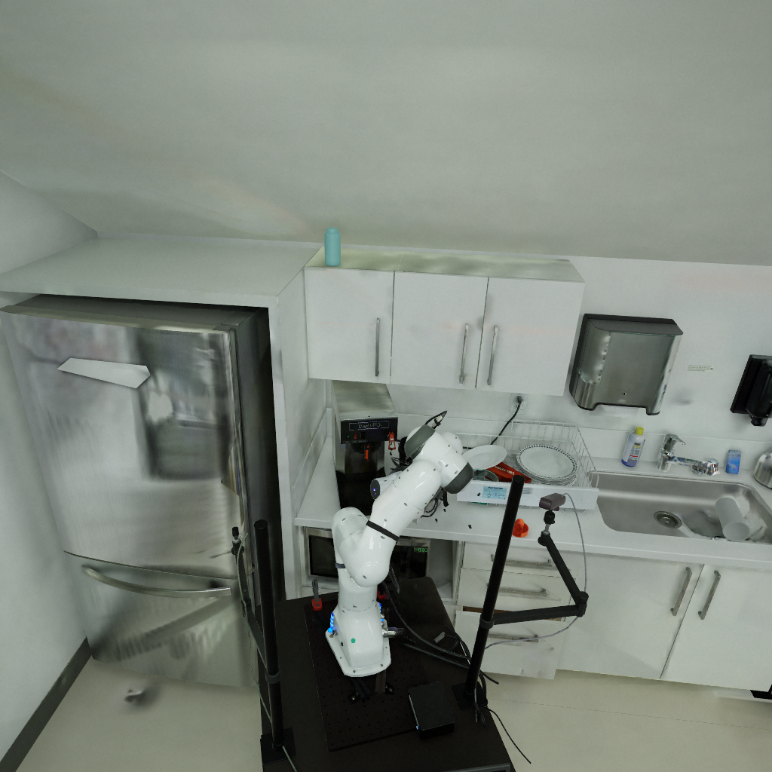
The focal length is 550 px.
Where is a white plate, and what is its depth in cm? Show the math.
Position in the image: (552, 456)
Edges: (517, 454), (577, 469)
Size in pixels = √((577 − 517)² + (469 − 454)²) = 62 px
Actual size ≈ 26.3 cm
Depth = focal length × actual size ÷ size in pixels = 550 × 26.3 ÷ 62 = 233.3 cm
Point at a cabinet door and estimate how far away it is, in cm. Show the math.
Position in the image: (421, 318)
Edges: (432, 386), (441, 274)
Size in pixels = √((441 − 432)² + (386 − 274)²) = 112 px
Actual size ≈ 45.3 cm
Depth = focal length × actual size ÷ size in pixels = 550 × 45.3 ÷ 112 = 222.5 cm
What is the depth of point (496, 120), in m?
1.334
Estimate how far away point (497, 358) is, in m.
2.126
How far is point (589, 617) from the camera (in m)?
2.301
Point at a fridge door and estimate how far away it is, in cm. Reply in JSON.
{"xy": [99, 435], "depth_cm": 183.8}
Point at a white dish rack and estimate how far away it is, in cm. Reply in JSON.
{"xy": [578, 494], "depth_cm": 219.5}
